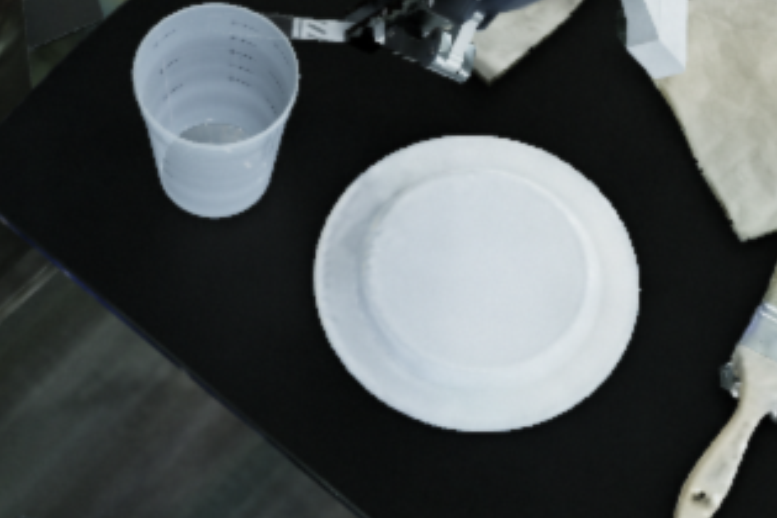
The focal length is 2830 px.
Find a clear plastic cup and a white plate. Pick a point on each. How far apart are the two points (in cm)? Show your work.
Clear plastic cup: at (230, 127), depth ~ 169.3 cm
White plate: at (477, 242), depth ~ 165.9 cm
Difference in the image plane ~ 16.3 cm
Depth difference = 169.3 - 165.9 = 3.4 cm
Straight-line distance = sqrt(difference in the image plane**2 + depth difference**2) = sqrt(16.3**2 + 3.4**2) = 16.7 cm
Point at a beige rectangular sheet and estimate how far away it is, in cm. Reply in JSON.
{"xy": [763, 77], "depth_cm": 174.0}
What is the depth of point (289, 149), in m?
1.694
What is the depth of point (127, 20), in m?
1.726
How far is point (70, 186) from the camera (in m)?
1.669
